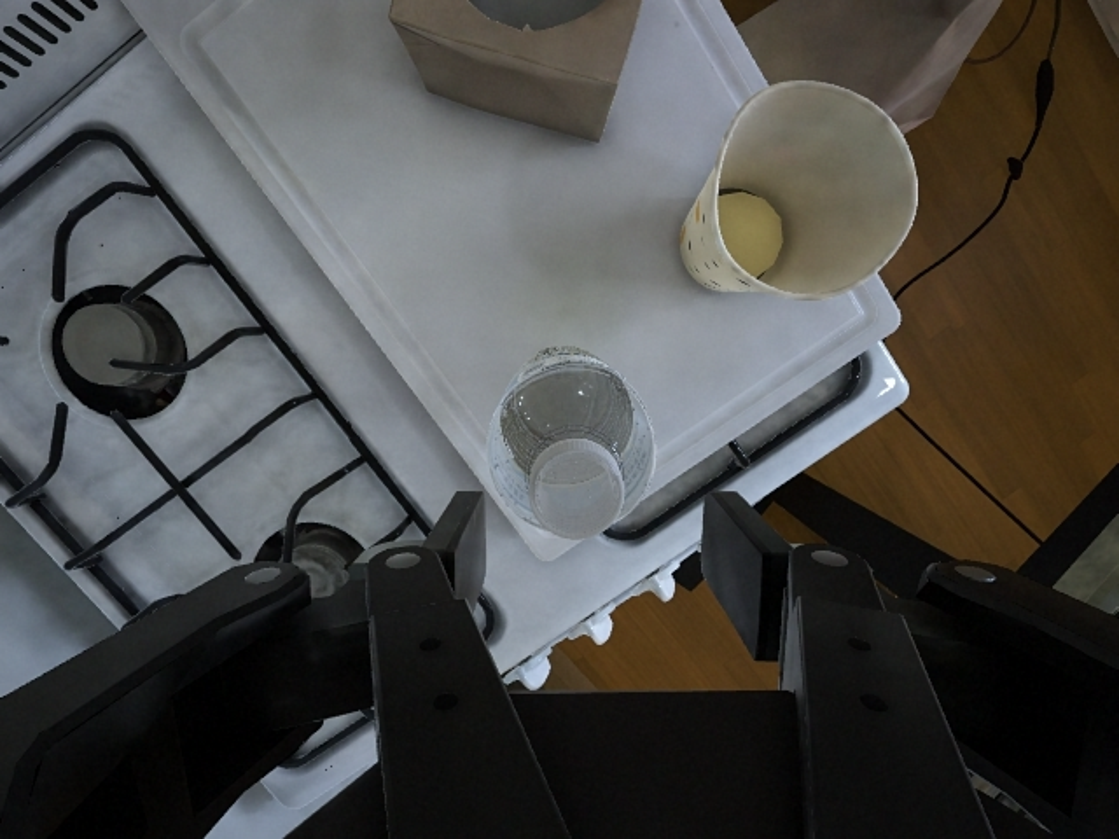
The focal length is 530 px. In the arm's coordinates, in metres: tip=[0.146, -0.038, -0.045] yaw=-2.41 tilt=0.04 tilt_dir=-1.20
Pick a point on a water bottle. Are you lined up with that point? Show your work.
Water bottle: pixel (590, 413)
Going straight down, the gripper lands at: (589, 503)
Offset right in the picture ≈ 0.002 m
Offset up in the picture ≈ 0.023 m
Picture right, in the arm's axes = (cos(yaw), sin(yaw)) = (cos(-2.41), sin(-2.41)) = (-0.744, -0.668)
Picture up, in the arm's axes = (-sin(yaw), cos(yaw)) = (0.668, -0.744)
Move = offset right * picture right + offset up * picture up = 0.002 * (-0.744, -0.668) + 0.023 * (0.668, -0.744) = (0.014, -0.018) m
Target = tip + move = (0.146, -0.038) + (0.014, -0.018) = (0.160, -0.056) m
Distance to move = sqrt(0.014^2 + (-0.018)^2) = 0.023 m
Lined up (within 0.02 m)? 0.023 >= 0.02, so no
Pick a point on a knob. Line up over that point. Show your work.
Knob: pixel (600, 631)
Going straight down, the gripper lands at: (589, 503)
Offset right in the picture ≈ 0.032 m
Offset up in the picture ≈ -0.207 m
Picture right, in the arm's axes = (cos(yaw), sin(yaw)) = (cos(-2.41), sin(-2.41)) = (-0.744, -0.668)
Picture up, in the arm's axes = (-sin(yaw), cos(yaw)) = (0.668, -0.744)
Move = offset right * picture right + offset up * picture up = 0.032 * (-0.744, -0.668) + (-0.207) * (0.668, -0.744) = (-0.162, 0.133) m
Target = tip + move = (0.146, -0.038) + (-0.162, 0.133) = (-0.016, 0.095) m
Distance to move = sqrt((-0.162)^2 + 0.133^2) = 0.210 m
Lined up before the move (within 0.02 m)? 0.210 >= 0.02, so no
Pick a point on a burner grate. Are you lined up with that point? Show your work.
Burner grate: pixel (161, 271)
Going straight down, the gripper lands at: (589, 503)
Offset right in the picture ≈ -0.264 m
Offset up in the picture ≈ 0.088 m
Picture right, in the arm's axes = (cos(yaw), sin(yaw)) = (cos(-2.41), sin(-2.41)) = (-0.744, -0.668)
Picture up, in the arm's axes = (-sin(yaw), cos(yaw)) = (0.668, -0.744)
Move = offset right * picture right + offset up * picture up = -0.264 * (-0.744, -0.668) + 0.088 * (0.668, -0.744) = (0.255, 0.111) m
Target = tip + move = (0.146, -0.038) + (0.255, 0.111) = (0.401, 0.073) m
Distance to move = sqrt(0.255^2 + 0.111^2) = 0.278 m
Lined up (within 0.02 m)? 0.278 >= 0.02, so no
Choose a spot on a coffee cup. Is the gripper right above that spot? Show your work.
Coffee cup: pixel (850, 182)
Going straight down, the gripper lands at: (589, 503)
Offset right in the picture ≈ 0.134 m
Offset up in the picture ≈ 0.121 m
Picture right, in the arm's axes = (cos(yaw), sin(yaw)) = (cos(-2.41), sin(-2.41)) = (-0.744, -0.668)
Picture up, in the arm's axes = (-sin(yaw), cos(yaw)) = (0.668, -0.744)
Move = offset right * picture right + offset up * picture up = 0.134 * (-0.744, -0.668) + 0.121 * (0.668, -0.744) = (-0.019, -0.180) m
Target = tip + move = (0.146, -0.038) + (-0.019, -0.180) = (0.127, -0.218) m
Distance to move = sqrt((-0.019)^2 + (-0.180)^2) = 0.181 m
Lined up (within 0.02 m)? 0.181 >= 0.02, so no
